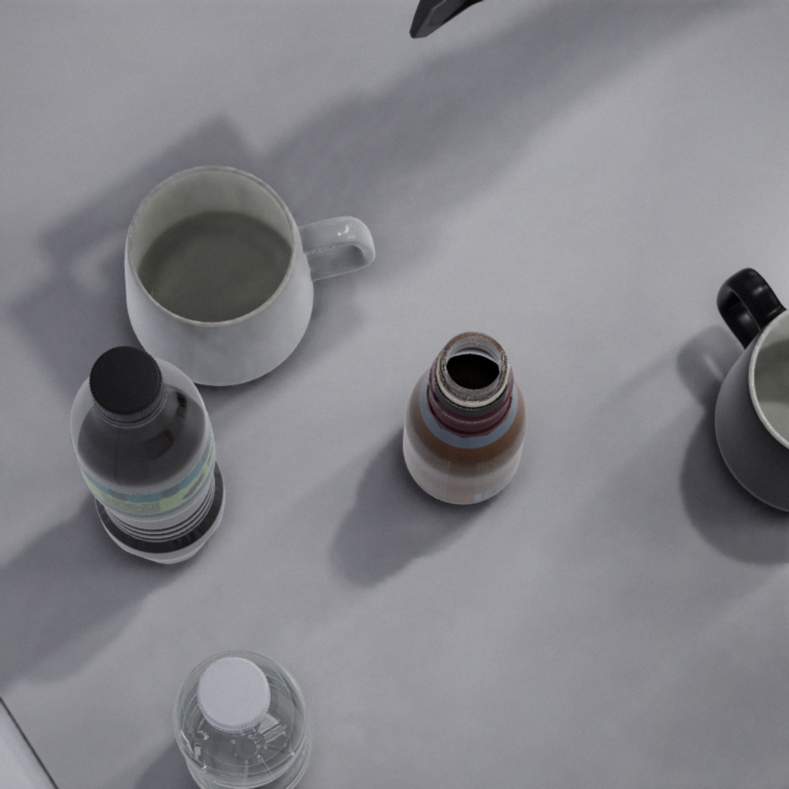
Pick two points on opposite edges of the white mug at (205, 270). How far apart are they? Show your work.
Physical size ≈ 10.2 cm
Edge pixels: (127, 237), (310, 315)
Size in pixels = sqrt((310 - 127)^2 + (315 - 237)^2) = 199 px
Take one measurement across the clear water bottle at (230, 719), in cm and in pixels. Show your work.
Physical size ≈ 6.1 cm
Edge pixels: (172, 719), (307, 719)
Size in pixels = 307 - 172 = 135 px
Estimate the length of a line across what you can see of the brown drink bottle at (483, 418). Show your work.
Physical size ≈ 5.9 cm
Edge pixels: (404, 413), (527, 422)
Size in pixels = sqrt((527 - 404)^2 + (422 - 413)^2) = 123 px
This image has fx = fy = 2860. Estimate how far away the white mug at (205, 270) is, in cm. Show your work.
Distance = focal length * physical size / size in pixels = 2860 * 10.2 / 199 = 146.6 cm
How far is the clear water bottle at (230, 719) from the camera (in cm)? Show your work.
Distance = focal length * physical size / size in pixels = 2860 * 6.1 / 135 = 129.2 cm
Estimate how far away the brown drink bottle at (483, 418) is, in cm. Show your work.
Distance = focal length * physical size / size in pixels = 2860 * 5.9 / 123 = 137.2 cm
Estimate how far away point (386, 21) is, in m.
1.497
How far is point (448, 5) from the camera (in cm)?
123.1
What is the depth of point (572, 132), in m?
1.483
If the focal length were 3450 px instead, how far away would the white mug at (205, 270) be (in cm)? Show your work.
Distance = focal length * physical size / size in pixels = 3450 * 10.2 / 199 = 176.8 cm
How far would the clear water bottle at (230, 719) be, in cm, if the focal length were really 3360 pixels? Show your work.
Distance = focal length * physical size / size in pixels = 3360 * 6.1 / 135 = 151.8 cm
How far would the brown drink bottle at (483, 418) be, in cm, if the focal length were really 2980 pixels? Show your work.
Distance = focal length * physical size / size in pixels = 2980 * 5.9 / 123 = 142.9 cm
